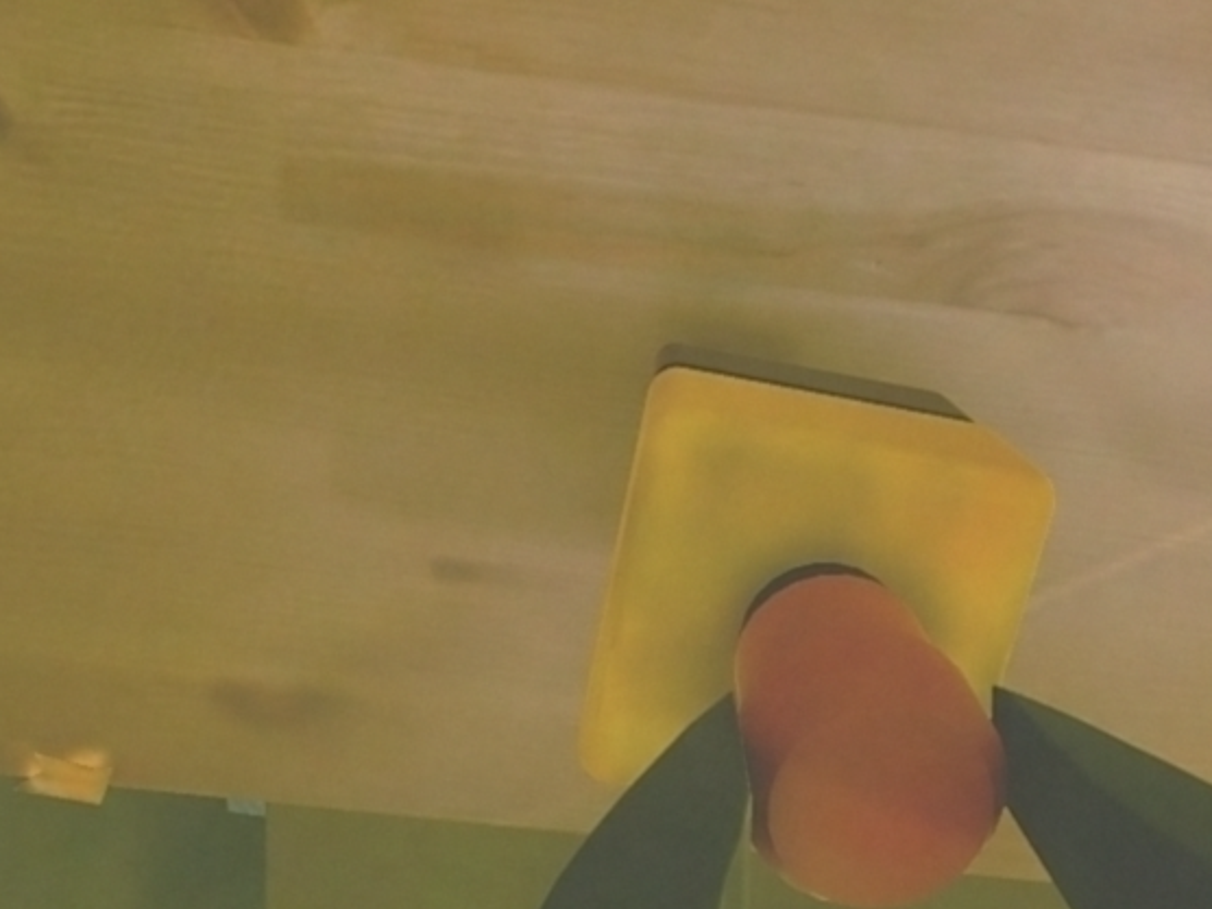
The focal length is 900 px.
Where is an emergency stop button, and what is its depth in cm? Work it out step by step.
Position in the image: (768, 500)
Edge pixels: (606, 591), (1004, 670)
Size in pixels = sqrt((1004 - 606)^2 + (670 - 591)^2) = 406 px
True size ≈ 7.3 cm
Distance from the camera = focal length * true size / size in pixels = 900 * 7.3 / 406 = 16.2 cm
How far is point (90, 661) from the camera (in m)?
0.274
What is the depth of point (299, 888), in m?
0.476
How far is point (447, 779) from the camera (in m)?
0.283
